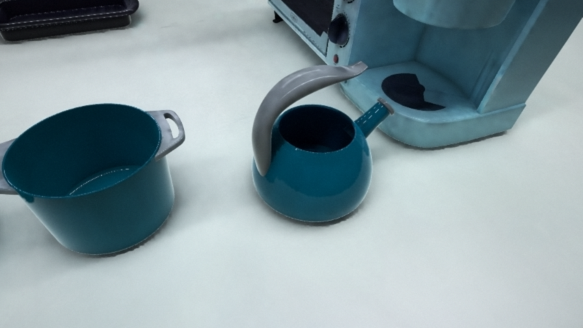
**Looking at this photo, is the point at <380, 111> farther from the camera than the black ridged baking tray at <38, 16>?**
no

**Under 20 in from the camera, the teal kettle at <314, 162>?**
yes

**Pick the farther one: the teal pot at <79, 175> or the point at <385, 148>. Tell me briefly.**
the point at <385, 148>

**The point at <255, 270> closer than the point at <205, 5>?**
yes

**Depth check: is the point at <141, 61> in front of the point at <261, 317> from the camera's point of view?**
no

